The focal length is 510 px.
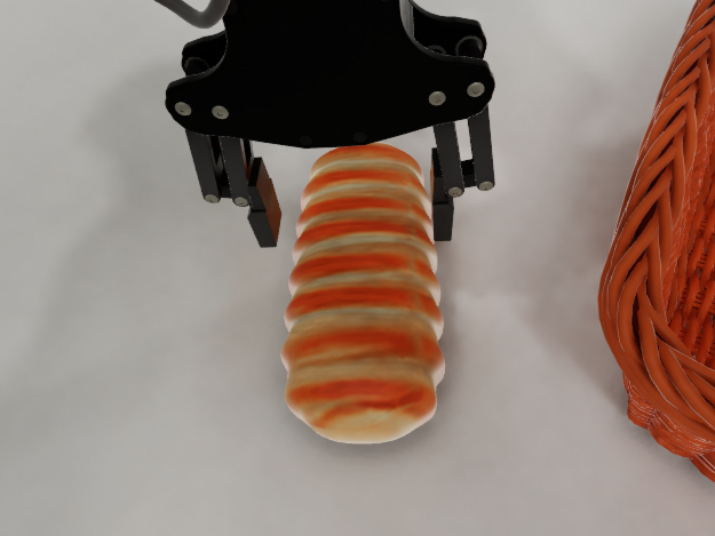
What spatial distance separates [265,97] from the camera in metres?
0.138

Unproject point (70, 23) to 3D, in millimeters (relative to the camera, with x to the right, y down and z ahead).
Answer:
(-242, -206, 429)

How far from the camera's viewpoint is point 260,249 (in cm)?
26.8

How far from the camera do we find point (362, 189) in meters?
0.227

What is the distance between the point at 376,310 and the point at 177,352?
0.343ft

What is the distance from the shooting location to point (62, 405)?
0.229 metres

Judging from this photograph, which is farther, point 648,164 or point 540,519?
point 540,519

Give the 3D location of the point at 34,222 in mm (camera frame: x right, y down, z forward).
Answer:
(-186, -27, 297)

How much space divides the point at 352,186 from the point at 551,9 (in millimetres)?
250

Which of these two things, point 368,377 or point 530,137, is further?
point 530,137

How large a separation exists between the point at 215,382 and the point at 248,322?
31 mm

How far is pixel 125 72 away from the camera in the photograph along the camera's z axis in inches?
14.85

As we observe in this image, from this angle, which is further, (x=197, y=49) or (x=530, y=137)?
(x=530, y=137)

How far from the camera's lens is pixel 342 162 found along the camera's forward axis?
239mm

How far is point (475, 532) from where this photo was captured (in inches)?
7.24

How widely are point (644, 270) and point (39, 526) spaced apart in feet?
0.756

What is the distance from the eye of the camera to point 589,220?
25.6 centimetres
